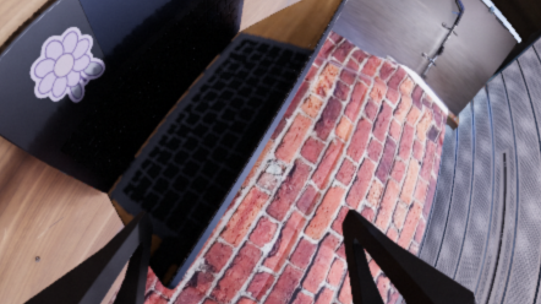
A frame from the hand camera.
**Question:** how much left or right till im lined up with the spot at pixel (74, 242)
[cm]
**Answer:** left 20.7

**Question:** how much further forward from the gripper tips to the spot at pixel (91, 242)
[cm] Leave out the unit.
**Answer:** 8.5

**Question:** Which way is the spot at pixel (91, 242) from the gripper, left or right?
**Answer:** left

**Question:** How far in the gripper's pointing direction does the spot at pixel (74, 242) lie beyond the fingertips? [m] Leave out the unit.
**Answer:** 0.057

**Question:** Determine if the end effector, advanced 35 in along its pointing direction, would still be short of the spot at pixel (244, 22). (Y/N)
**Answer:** N

